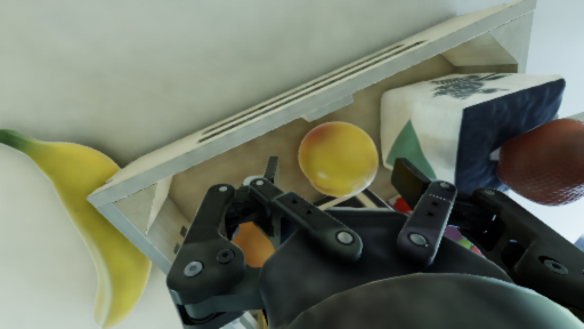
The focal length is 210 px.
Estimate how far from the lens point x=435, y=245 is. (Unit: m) ~0.072 meters
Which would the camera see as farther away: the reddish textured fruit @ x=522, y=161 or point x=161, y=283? point x=161, y=283
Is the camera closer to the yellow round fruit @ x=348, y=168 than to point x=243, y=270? no
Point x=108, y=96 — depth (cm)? ~14.6 centimeters
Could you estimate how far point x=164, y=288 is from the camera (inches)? ~8.6 inches
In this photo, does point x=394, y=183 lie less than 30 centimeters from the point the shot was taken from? yes
